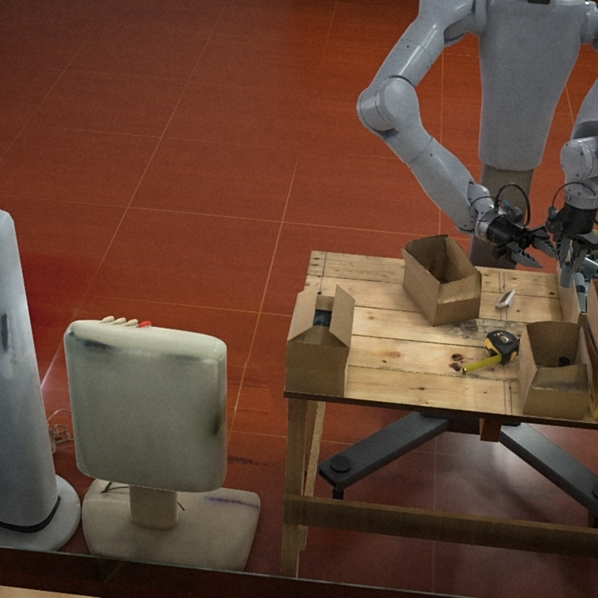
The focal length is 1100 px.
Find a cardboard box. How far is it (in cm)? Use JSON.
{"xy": [553, 392], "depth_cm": 221.0}
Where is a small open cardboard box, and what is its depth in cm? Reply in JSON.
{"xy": [436, 266], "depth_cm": 261.9}
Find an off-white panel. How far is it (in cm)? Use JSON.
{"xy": [136, 443], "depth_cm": 256.1}
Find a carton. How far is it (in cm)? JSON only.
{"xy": [314, 385], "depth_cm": 226.3}
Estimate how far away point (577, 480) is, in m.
2.85
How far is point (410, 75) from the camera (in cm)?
238.2
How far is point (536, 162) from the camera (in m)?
2.63
